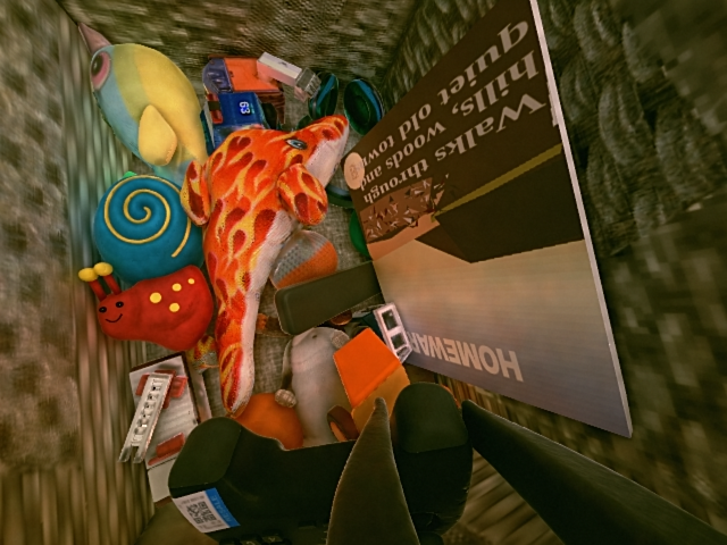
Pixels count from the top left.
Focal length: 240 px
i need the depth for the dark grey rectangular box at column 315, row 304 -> 232 mm.
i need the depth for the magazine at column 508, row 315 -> 185 mm.
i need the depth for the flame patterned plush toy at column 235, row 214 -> 211 mm.
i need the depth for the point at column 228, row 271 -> 221 mm.
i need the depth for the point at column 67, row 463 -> 159 mm.
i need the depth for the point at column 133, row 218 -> 192 mm.
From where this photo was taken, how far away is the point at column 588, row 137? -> 150 mm.
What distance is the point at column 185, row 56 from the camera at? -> 269 mm.
